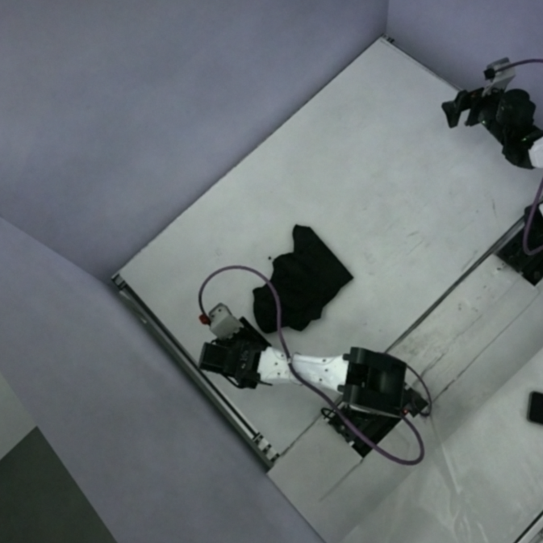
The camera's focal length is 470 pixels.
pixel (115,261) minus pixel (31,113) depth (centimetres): 50.5
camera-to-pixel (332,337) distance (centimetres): 125.4
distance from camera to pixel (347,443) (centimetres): 115.0
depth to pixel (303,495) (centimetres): 112.4
